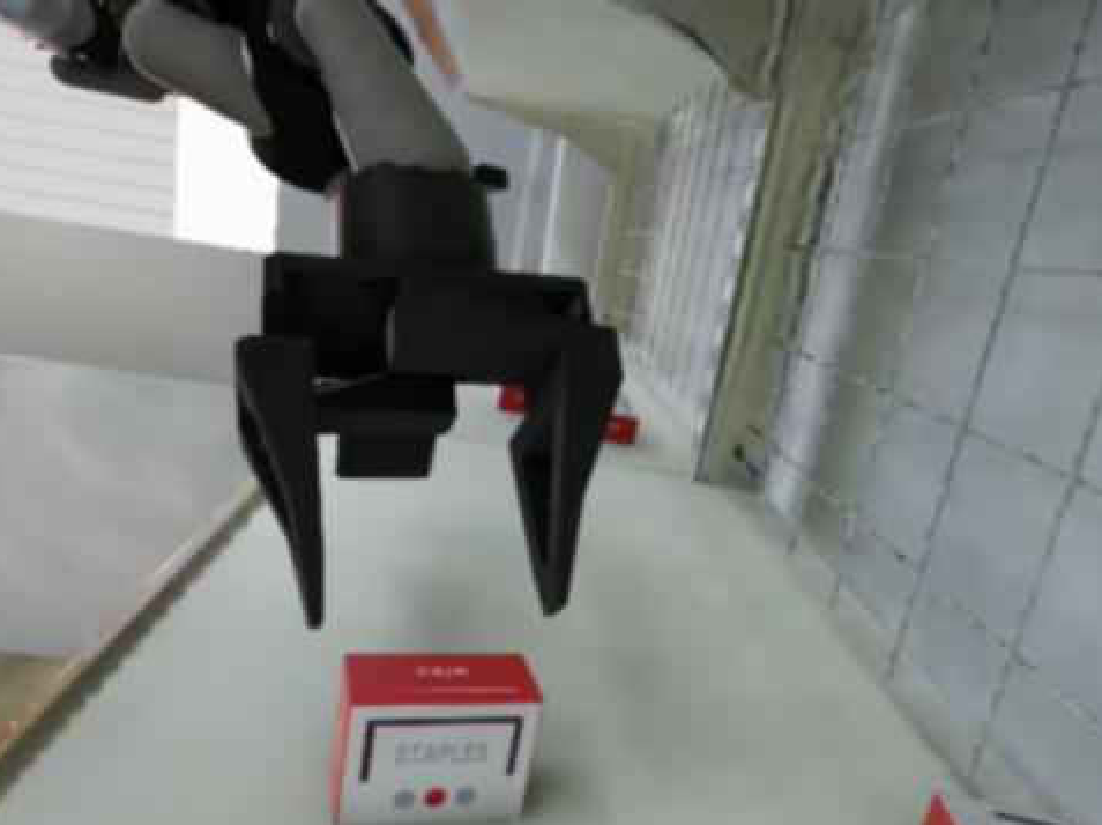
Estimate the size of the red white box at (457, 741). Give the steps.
Physical size ≈ 5.6 cm
Edges: (333, 741), (535, 741)
Size in the image = 535 - 333 = 202 px
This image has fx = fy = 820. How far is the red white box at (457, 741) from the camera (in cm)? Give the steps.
Depth = focal length * physical size / size in the image = 820 * 5.6 / 202 = 22.7 cm
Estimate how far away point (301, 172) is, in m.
0.302
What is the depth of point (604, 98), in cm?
119.5
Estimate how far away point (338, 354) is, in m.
0.280
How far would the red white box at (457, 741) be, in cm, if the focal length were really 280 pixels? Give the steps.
Depth = focal length * physical size / size in the image = 280 * 5.6 / 202 = 7.8 cm
